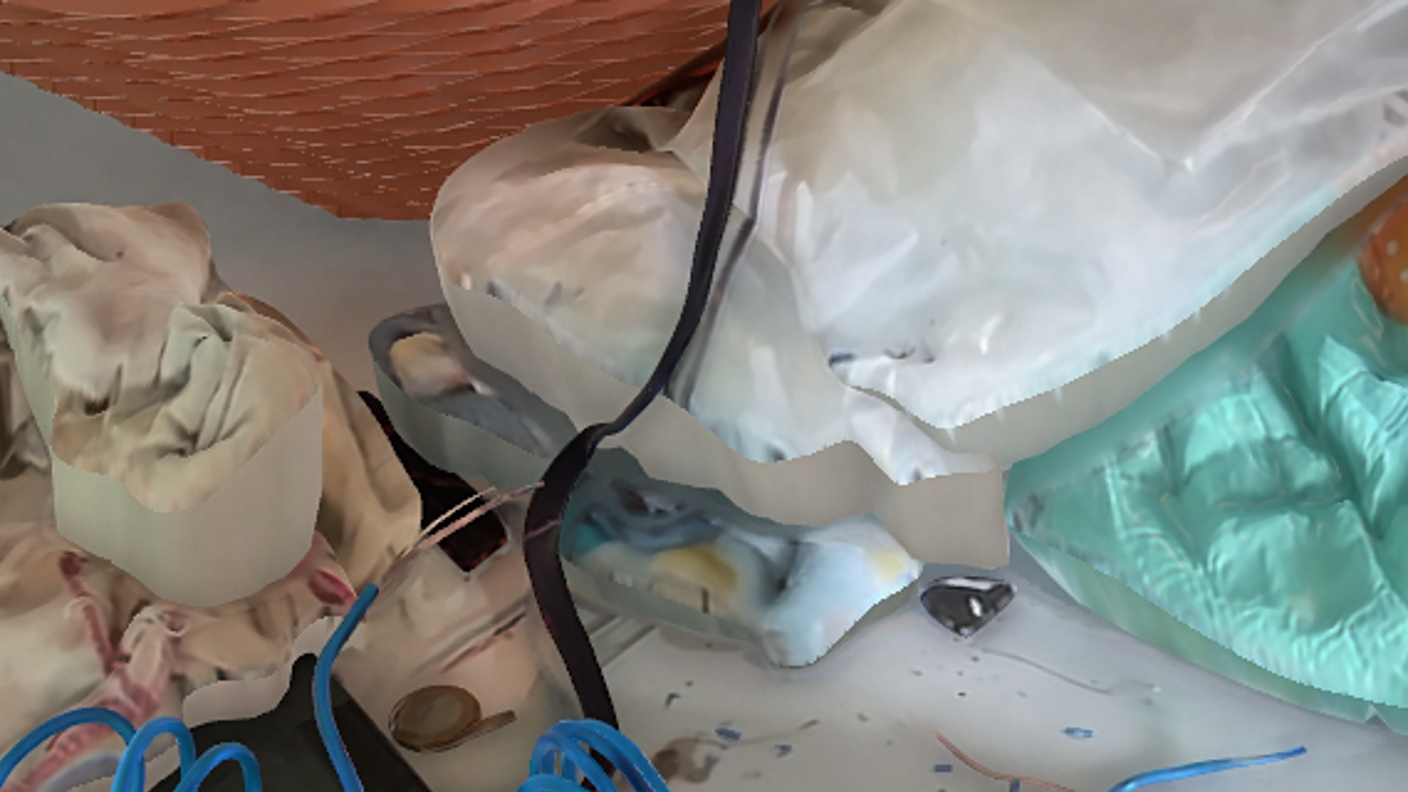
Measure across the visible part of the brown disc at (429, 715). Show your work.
Actual span ≈ 2.5 cm
Opposite edges: (391, 735), (472, 694)
Apparent span = √((472 − 391)² + (735 − 694)²) = 91 px
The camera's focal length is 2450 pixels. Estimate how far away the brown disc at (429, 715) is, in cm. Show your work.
Distance = focal length × actual span ÷ apparent span = 2450 × 2.5 ÷ 91 = 67.3 cm
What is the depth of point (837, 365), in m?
0.63
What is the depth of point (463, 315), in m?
0.68
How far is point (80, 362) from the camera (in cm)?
60.3
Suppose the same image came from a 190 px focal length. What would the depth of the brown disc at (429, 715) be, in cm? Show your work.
Distance = focal length × actual span ÷ apparent span = 190 × 2.5 ÷ 91 = 5.2 cm
